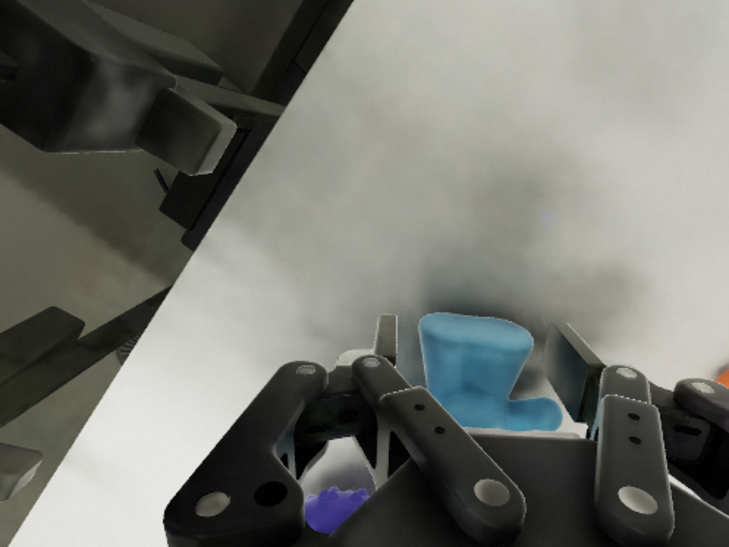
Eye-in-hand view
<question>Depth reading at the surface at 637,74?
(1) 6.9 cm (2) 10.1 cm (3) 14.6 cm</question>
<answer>3</answer>
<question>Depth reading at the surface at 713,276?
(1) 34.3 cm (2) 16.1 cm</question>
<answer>2</answer>
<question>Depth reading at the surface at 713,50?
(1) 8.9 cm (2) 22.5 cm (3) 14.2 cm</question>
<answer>3</answer>
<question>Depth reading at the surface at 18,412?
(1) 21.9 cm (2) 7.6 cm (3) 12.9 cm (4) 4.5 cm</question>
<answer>1</answer>
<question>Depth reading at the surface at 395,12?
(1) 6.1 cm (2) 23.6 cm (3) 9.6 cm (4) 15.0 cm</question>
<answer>4</answer>
